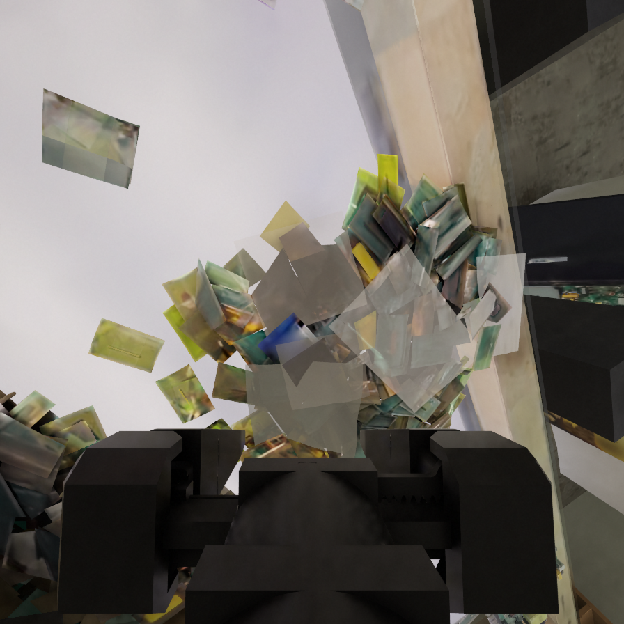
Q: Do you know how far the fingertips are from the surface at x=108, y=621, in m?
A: 0.232 m
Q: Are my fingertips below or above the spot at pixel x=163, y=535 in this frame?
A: above
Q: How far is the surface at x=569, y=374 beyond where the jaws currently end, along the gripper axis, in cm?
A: 18.4 cm
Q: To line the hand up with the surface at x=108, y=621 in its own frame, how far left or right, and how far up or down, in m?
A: left 0.162 m and down 0.163 m
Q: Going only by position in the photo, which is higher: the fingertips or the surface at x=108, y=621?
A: the fingertips
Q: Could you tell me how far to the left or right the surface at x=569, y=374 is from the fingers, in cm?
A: right 40.2 cm
